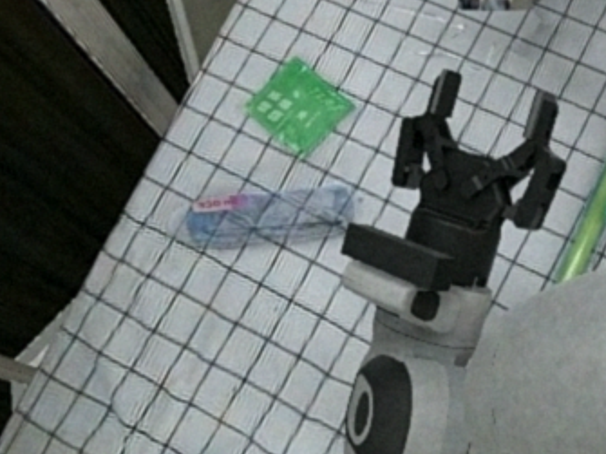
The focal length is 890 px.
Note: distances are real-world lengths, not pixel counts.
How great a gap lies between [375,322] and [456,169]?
0.459ft

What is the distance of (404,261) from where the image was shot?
650 mm

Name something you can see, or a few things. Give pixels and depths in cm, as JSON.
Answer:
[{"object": "green packet", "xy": [303, 118], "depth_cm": 101.5}, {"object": "translucent blue plastic container", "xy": [255, 210], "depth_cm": 97.9}]

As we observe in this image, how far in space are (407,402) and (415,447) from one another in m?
0.03

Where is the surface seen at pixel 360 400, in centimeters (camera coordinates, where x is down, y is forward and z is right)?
(12.7, 65.0, 4.3)

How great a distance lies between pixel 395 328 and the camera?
69.3 centimetres

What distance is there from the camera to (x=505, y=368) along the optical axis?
0.38 meters

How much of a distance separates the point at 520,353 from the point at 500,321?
0.174ft

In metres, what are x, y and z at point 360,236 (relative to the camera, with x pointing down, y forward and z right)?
(0.007, 0.681, 0.045)

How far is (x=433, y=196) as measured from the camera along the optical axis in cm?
71.8

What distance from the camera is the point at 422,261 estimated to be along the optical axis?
63.9cm

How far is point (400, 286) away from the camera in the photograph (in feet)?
2.11

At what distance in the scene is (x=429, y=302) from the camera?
0.66m

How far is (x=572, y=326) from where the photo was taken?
13.28 inches
